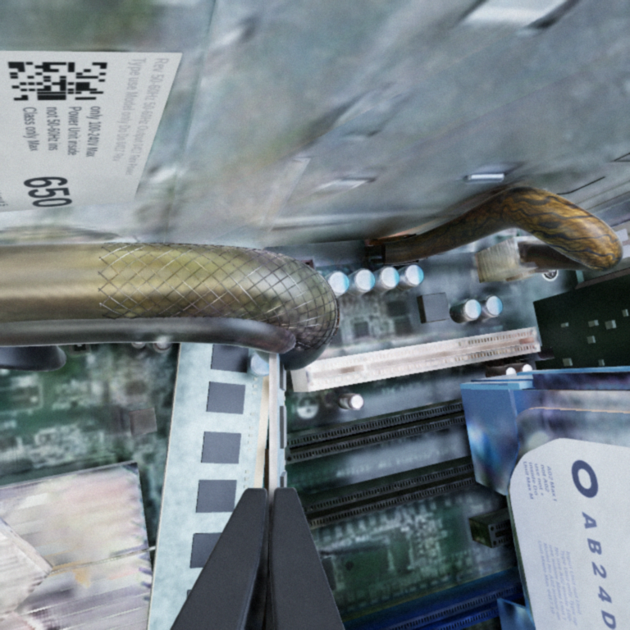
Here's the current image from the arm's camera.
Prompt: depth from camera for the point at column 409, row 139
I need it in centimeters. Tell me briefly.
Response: The estimated depth of the point at column 409, row 139 from the camera is 11.1 centimeters.

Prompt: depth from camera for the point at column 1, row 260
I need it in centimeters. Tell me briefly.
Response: The estimated depth of the point at column 1, row 260 from the camera is 8.8 centimeters.

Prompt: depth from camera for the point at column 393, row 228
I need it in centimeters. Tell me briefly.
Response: The estimated depth of the point at column 393, row 228 from the camera is 18.6 centimeters.

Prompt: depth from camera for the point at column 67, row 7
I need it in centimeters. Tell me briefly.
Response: The estimated depth of the point at column 67, row 7 from the camera is 6.2 centimeters.

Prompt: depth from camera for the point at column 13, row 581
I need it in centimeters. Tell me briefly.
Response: The estimated depth of the point at column 13, row 581 from the camera is 11.0 centimeters.

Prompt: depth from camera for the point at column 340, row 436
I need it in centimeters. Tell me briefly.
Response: The estimated depth of the point at column 340, row 436 from the camera is 17.1 centimeters.

